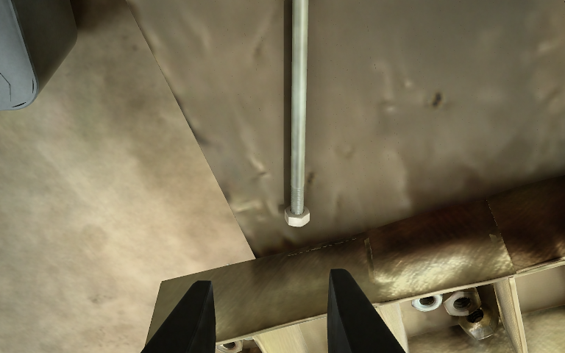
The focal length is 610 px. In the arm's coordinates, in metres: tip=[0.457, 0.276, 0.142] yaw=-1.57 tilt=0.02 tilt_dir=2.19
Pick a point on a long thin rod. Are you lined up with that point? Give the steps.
Long thin rod: pixel (298, 86)
Going straight down, the gripper lands at: (280, 67)
Offset right in the image ≈ 0.006 m
Offset up in the image ≈ -0.004 m
Image right, in the arm's axes = (cos(yaw), sin(yaw)) = (cos(-1.57), sin(-1.57)) = (0.001, -1.000)
Image up, in the arm's axes = (-sin(yaw), cos(yaw)) = (1.000, 0.001)
Move = offset right × image right + offset up × image up = 0.006 × (0.001, -1.000) + (-0.004) × (1.000, 0.001) = (-0.004, -0.006) m
Target = tip + move = (0.457, 0.276) + (-0.004, -0.006) = (0.453, 0.270) m
Length of the move = √((-0.004)² + (-0.006)²) = 0.007 m
Lined up (within 0.02 m)? 0.007 < 0.02, so yes
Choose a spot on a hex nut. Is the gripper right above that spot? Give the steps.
Hex nut: pixel (490, 327)
Going straight down, the gripper lands at: (280, 67)
Offset right in the image ≈ 0.084 m
Offset up in the image ≈ -0.105 m
Image right, in the arm's axes = (cos(yaw), sin(yaw)) = (cos(-1.57), sin(-1.57)) = (0.001, -1.000)
Image up, in the arm's axes = (-sin(yaw), cos(yaw)) = (1.000, 0.001)
Move = offset right × image right + offset up × image up = 0.084 × (0.001, -1.000) + (-0.105) × (1.000, 0.001) = (-0.105, -0.084) m
Target = tip + move = (0.457, 0.276) + (-0.105, -0.084) = (0.352, 0.192) m
Length of the move = √((-0.105)² + (-0.084)²) = 0.134 m
Lined up (within 0.02 m)? 0.134 ≥ 0.02, so no
